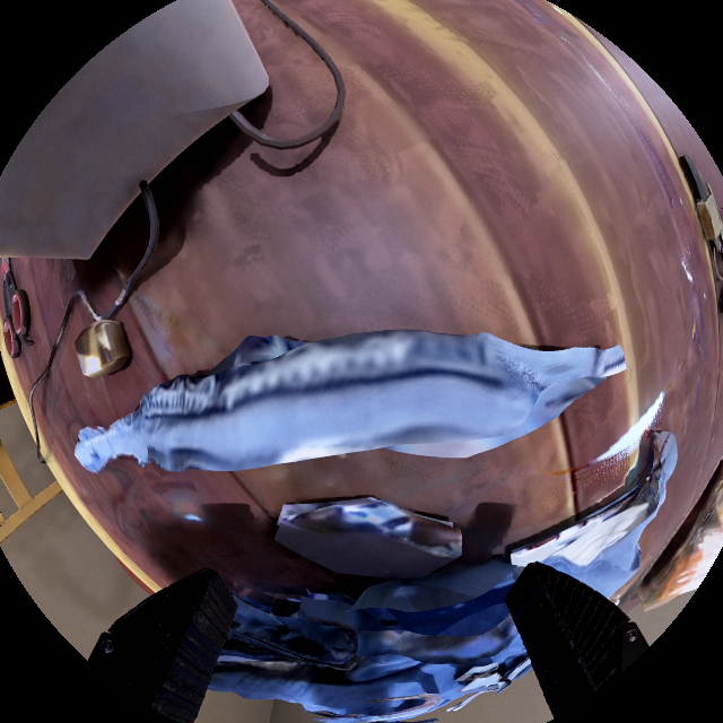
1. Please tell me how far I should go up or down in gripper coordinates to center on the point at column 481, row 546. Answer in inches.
1.3 in down
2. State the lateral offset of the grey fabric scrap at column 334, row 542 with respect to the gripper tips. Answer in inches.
0.7 in left
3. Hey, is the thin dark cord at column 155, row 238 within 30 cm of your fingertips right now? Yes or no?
yes
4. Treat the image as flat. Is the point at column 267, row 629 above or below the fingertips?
below
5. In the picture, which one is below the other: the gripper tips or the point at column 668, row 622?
the point at column 668, row 622
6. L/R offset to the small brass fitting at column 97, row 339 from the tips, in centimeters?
12.0 cm left
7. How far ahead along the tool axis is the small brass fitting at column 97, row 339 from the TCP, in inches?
0.4 in
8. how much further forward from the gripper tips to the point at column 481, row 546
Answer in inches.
1.0 in
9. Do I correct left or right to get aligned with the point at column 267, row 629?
left
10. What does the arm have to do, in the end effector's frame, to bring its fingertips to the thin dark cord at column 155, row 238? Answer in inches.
3.1 in left, 4.9 in up, 0.3 in forward
